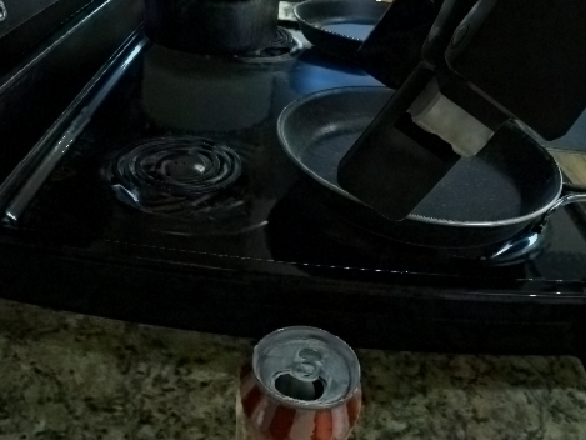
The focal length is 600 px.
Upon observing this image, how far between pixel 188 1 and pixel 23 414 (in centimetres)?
59.8

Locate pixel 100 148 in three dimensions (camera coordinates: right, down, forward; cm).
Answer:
(-19.6, -7.1, 58.8)

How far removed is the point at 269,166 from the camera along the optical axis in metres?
0.598

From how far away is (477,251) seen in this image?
1.815 ft

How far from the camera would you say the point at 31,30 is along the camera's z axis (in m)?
0.530

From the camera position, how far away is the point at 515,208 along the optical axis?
54.8 centimetres

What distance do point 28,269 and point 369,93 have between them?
0.407 meters

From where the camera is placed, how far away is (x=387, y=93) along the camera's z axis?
0.663 meters

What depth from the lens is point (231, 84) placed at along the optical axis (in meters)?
0.778

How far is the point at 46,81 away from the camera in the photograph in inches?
21.59

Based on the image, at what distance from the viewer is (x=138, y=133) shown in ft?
2.056

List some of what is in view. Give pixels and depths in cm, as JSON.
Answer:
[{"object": "pot", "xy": [164, 24], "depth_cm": 80.8}]

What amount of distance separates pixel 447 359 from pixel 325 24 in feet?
2.366

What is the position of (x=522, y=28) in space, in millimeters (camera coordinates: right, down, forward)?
(41, -32, 97)

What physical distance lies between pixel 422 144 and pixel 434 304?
0.327 m
